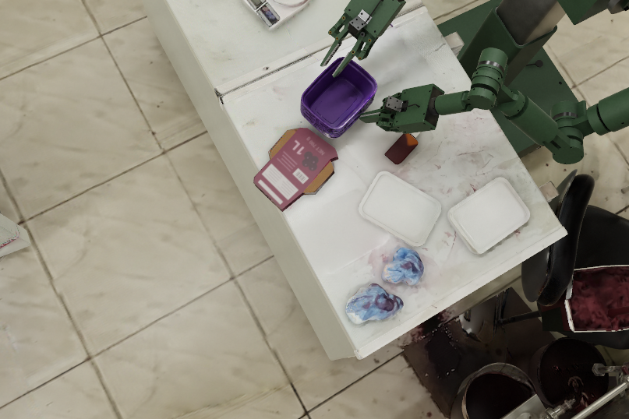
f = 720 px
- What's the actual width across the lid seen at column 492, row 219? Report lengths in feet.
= 0.6
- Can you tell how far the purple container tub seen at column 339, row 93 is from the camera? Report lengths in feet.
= 5.7
